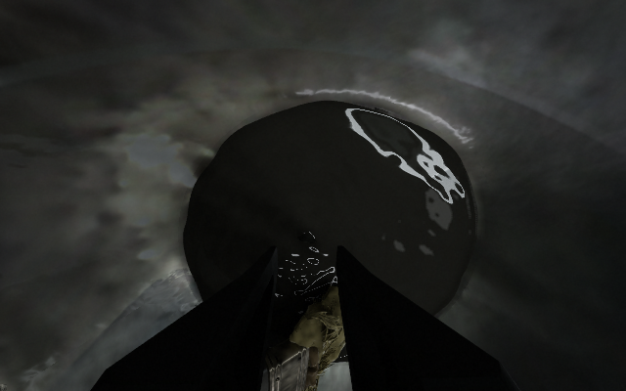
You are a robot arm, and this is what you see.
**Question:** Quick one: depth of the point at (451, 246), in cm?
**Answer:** about 14.3 cm

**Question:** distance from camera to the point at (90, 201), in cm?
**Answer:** about 9.2 cm

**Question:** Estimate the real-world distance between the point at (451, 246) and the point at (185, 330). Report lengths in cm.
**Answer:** about 15.8 cm

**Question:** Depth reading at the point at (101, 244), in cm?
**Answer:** about 10.2 cm

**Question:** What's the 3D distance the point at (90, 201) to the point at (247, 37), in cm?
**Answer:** about 9.9 cm

